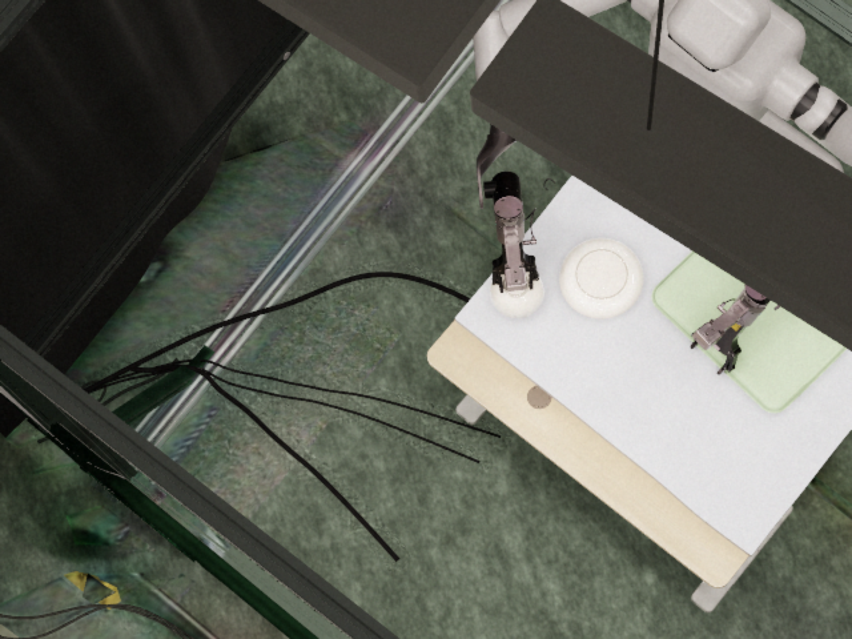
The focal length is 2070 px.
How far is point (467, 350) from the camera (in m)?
4.401
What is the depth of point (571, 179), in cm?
446.7
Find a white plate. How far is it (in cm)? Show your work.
Location: (611, 266)
Endpoints: (572, 249), (630, 307)
Size in pixels = sqrt((630 - 572)^2 + (307 - 249)^2) = 82 px
Physical size ≈ 17.5 cm
Depth = focal length * physical size / size in pixels = 2070 * 17.5 / 82 = 441.8 cm
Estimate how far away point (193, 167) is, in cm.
418.8
